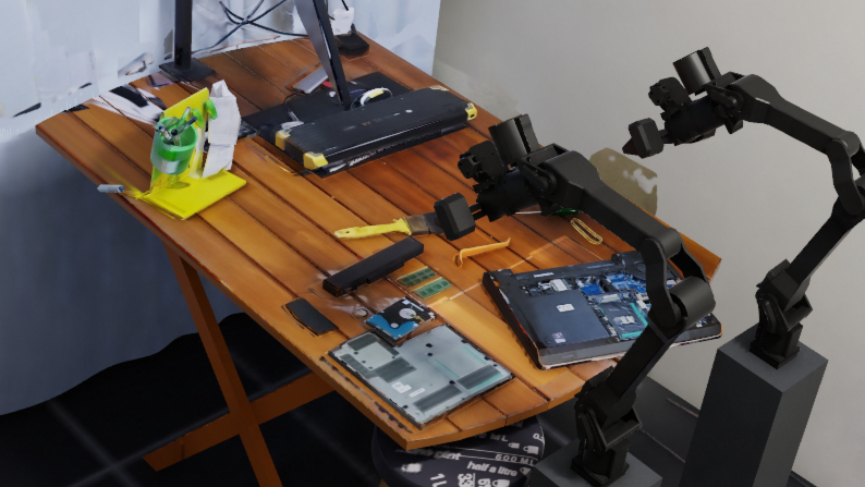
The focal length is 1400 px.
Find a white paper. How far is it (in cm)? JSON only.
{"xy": [230, 117], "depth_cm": 258.5}
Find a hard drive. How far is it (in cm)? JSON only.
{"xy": [406, 316], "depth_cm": 232.4}
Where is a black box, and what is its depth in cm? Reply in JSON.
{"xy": [366, 126], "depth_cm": 272.5}
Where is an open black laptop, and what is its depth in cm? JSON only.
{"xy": [532, 303], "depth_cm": 237.0}
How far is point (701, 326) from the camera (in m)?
2.404
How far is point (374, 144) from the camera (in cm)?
268.7
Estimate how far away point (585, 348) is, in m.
2.306
